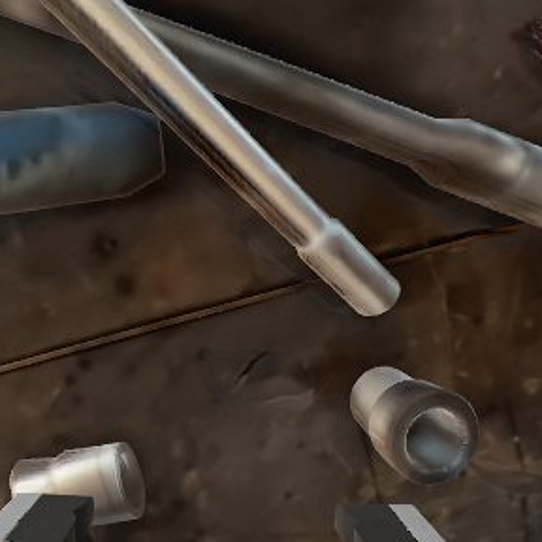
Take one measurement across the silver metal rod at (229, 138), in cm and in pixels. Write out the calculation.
Real size ≈ 1.5 cm
Endpoints: (207, 162), (242, 126)
Apparent size = √((242 - 207)² + (162 - 126)²) = 50 px
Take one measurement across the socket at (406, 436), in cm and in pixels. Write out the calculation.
Real size ≈ 2.9 cm
Endpoints: (393, 468), (429, 382)
Apparent size = √((429 - 393)² + (468 - 382)²) = 93 px
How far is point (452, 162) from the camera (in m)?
0.131
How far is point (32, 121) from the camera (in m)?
0.122
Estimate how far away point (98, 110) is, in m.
0.125
